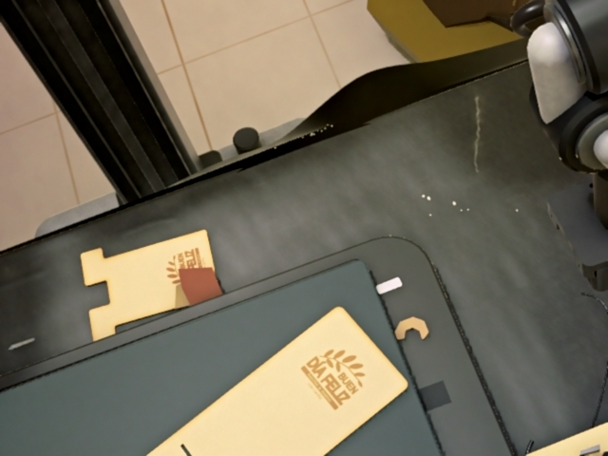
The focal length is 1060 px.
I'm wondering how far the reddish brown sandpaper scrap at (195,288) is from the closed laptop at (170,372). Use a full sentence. A string stretched from the closed laptop at (170,372) to the reddish brown sandpaper scrap at (195,288) would measure 80 mm.
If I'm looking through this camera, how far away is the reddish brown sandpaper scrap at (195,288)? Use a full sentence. The distance between the lens and the reddish brown sandpaper scrap at (195,288) is 856 mm.
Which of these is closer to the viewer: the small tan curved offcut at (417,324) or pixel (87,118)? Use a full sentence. Measured from the camera, the closer of the small tan curved offcut at (417,324) and pixel (87,118) is the small tan curved offcut at (417,324).
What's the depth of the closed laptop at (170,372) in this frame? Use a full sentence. The closed laptop at (170,372) is at a depth of 807 mm.
